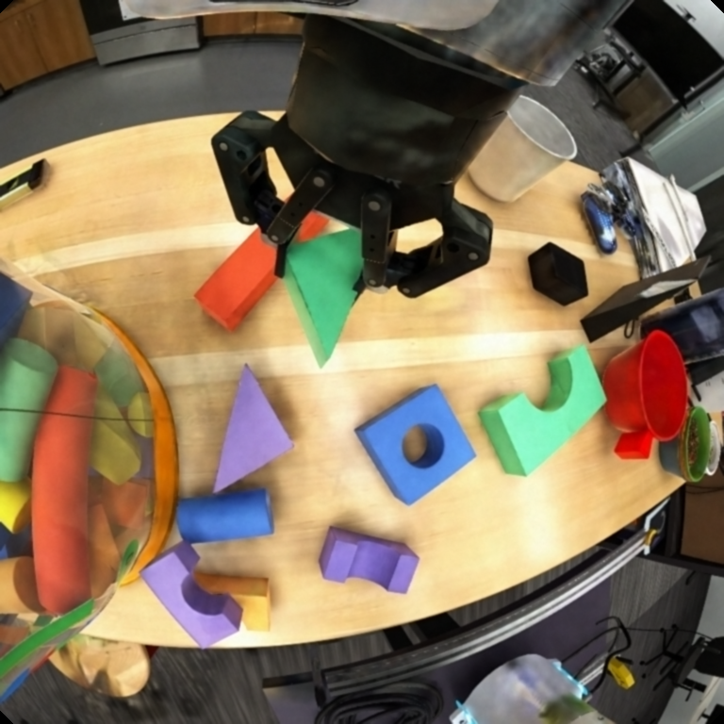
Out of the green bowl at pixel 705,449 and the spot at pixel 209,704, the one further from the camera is the spot at pixel 209,704.
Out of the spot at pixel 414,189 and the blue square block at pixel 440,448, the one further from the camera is the blue square block at pixel 440,448.
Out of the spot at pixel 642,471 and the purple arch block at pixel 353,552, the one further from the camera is the spot at pixel 642,471.
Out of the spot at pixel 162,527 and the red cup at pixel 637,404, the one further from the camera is the red cup at pixel 637,404.
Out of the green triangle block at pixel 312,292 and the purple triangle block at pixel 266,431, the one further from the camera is the purple triangle block.
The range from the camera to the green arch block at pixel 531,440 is 301 mm.
